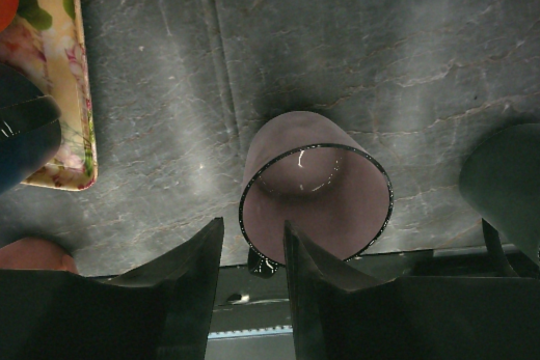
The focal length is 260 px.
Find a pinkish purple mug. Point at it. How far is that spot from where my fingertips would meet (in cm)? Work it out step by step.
Where the fingertips would meet: at (251, 216), depth ≈ 14.2 cm
Pinkish purple mug: at (348, 211), depth ≈ 19.6 cm
Ahead = object depth - fingertip depth = 19.6 - 14.2 = 5.4 cm
Right of the fingertips ≈ 7.1 cm
Down from the fingertips ≈ 0.2 cm
Straight-line distance = √(ahead² + right² + down²) = √(5.4² + 7.1² + 0.2²) = 8.9 cm
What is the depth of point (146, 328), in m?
0.058
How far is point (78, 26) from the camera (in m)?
0.161
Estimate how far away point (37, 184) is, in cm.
21.4
